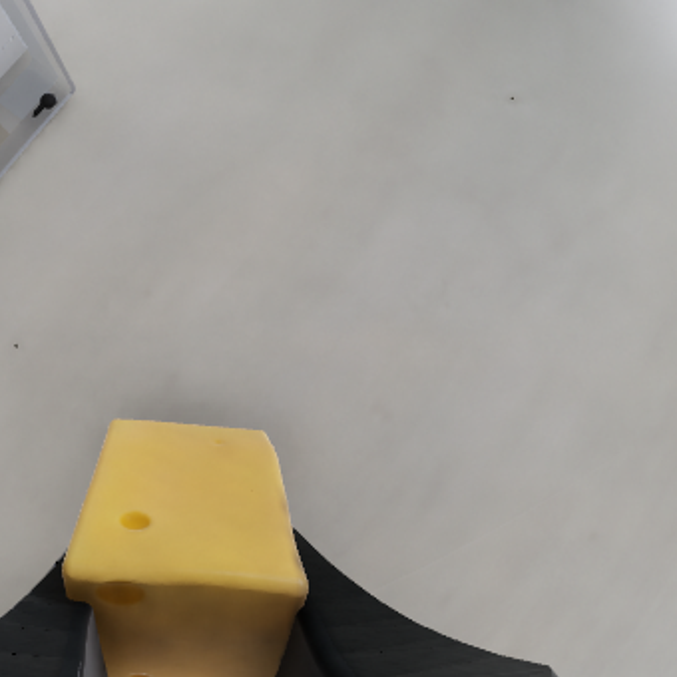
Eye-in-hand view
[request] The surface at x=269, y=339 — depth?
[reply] approx. 155 millimeters
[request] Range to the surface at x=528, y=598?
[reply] approx. 163 millimeters
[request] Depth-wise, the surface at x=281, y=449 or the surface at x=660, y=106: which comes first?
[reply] the surface at x=281, y=449
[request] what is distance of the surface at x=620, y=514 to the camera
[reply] approx. 169 millimeters
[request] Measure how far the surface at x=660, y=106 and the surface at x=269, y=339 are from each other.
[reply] approx. 153 millimeters
